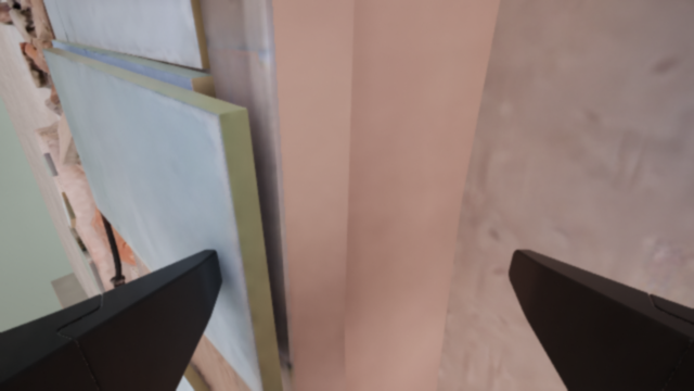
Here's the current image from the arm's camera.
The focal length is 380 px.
Give me the range from the camera to the rectangular tile offcuts at [99, 282]. Answer: 62.3 centimeters
Work out how far the point at [691, 194] is from the camera's viewpoint. Answer: 16.6 centimeters
distance from the point at [589, 288] to the rectangular tile offcuts at [99, 282]? Answer: 72.1 centimeters
Q: distance between the point at [88, 313] and the point at [191, 34]? Answer: 7.6 centimeters
